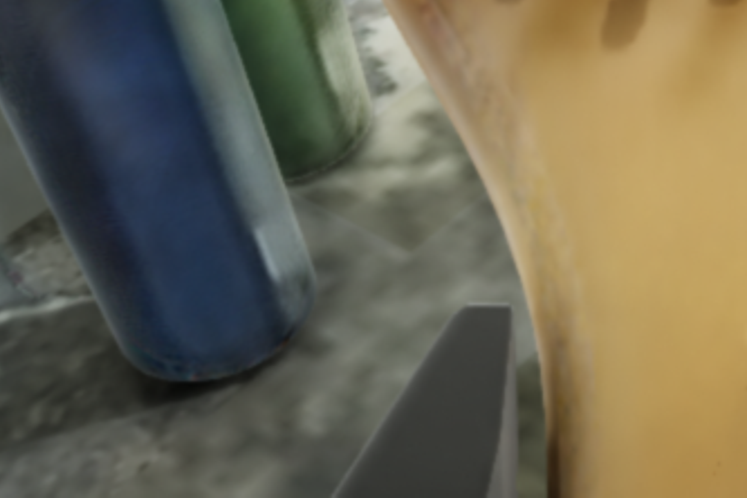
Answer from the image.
Q: you're the gripper. is the blue bottle at 158,173 less than 20 centimeters from your fingertips? Reply YES or NO.
A: NO
